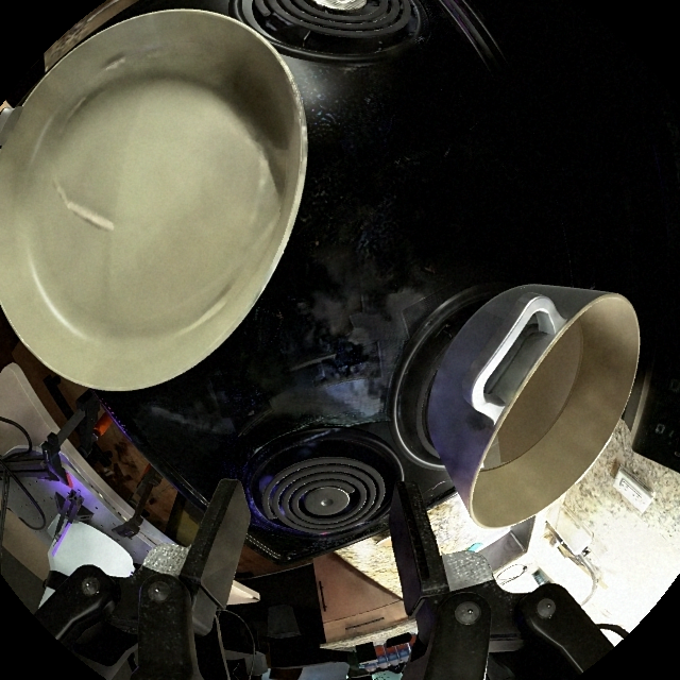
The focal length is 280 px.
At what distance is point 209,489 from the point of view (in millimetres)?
278

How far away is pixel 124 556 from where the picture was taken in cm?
28.1

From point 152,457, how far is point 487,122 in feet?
1.63

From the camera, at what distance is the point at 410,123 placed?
0.19m

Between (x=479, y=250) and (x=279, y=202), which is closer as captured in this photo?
(x=279, y=202)

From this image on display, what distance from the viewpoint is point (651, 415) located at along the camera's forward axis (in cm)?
18.6

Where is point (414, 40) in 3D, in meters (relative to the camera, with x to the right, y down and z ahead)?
(0.072, -0.288, 0.157)

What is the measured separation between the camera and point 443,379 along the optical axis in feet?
0.75

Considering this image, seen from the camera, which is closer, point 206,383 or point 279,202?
point 279,202

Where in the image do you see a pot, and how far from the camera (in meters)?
(490,400), 0.148 meters

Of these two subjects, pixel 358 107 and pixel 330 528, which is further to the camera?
pixel 330 528

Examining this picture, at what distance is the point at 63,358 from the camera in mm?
151

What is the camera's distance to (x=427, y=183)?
0.21 metres

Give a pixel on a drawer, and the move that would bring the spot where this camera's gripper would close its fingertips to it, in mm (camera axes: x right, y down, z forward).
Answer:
[330,628], offset (-39, 1411, 825)

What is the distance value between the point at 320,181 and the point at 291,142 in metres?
0.05

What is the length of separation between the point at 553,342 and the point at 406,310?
0.434ft

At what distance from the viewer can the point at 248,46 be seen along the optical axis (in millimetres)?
109

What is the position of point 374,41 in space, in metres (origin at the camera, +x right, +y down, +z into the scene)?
(0.035, -0.303, 0.172)

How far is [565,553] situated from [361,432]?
1.08 metres

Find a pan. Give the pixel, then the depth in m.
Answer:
(106, 155), 0.141 m
